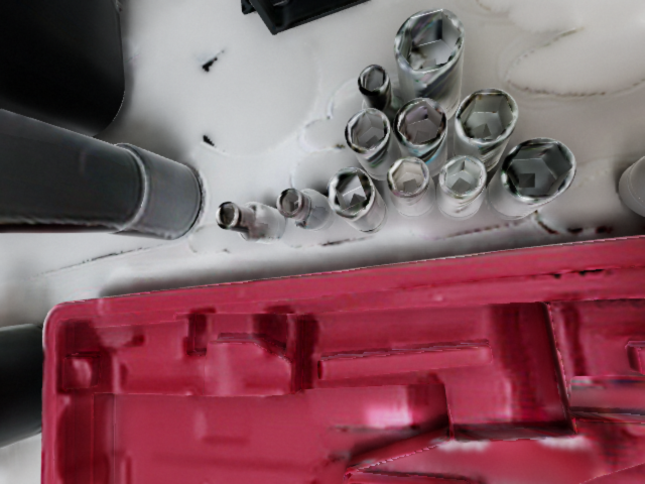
Which is farther away in this picture, the silver socket @ [483, 133] or the spot at pixel [307, 57]?
Answer:
spot at pixel [307, 57]
How far back from the lens is the spot at pixel [219, 278], in millimeters? Leave out the unit.
Answer:
118
Is the spot at pixel [441, 329] more remote from the camera than the spot at pixel [154, 25]? Write 1 for yes and 0 for no.
Answer:
0
